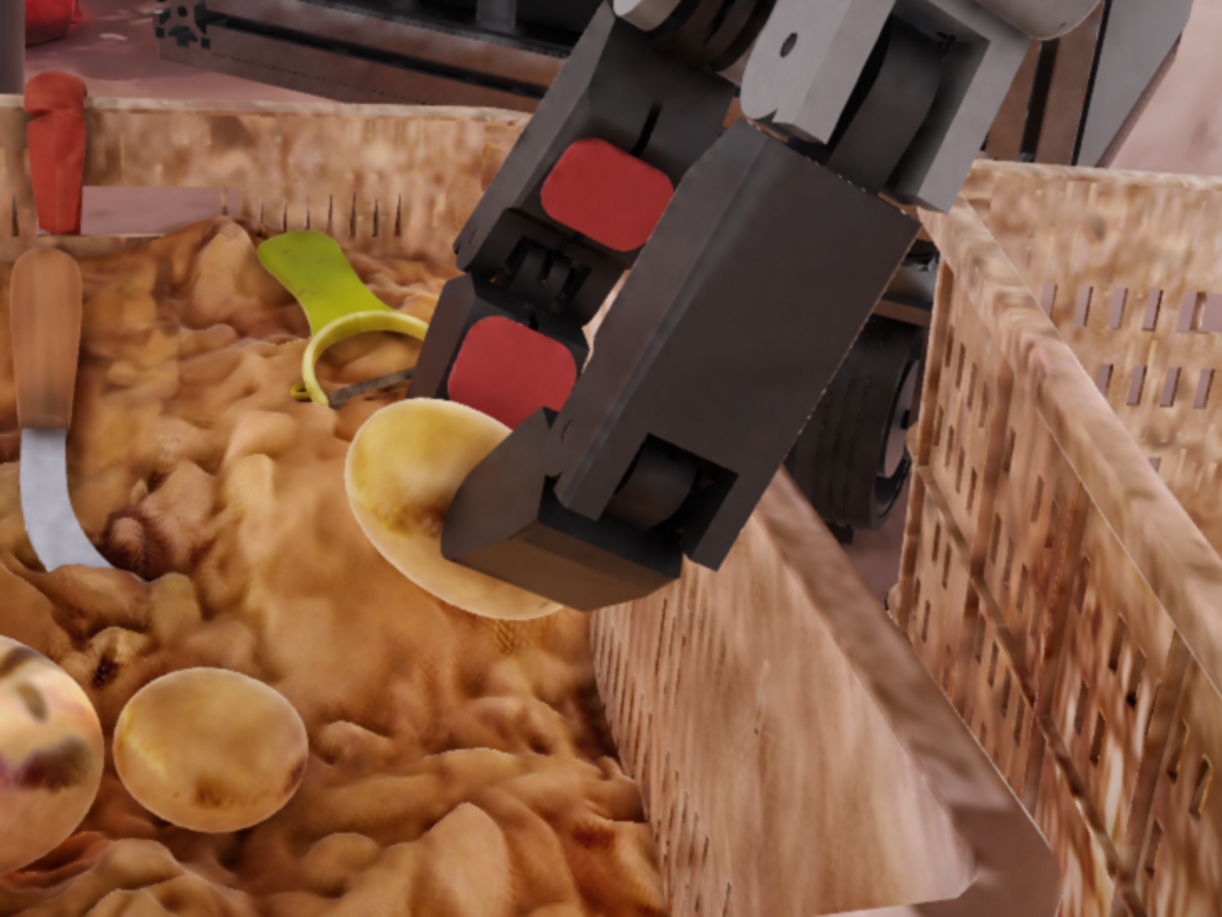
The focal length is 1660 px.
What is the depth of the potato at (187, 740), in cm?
51.0
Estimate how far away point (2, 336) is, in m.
0.692
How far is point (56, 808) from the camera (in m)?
0.480
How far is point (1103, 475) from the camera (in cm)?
47.6
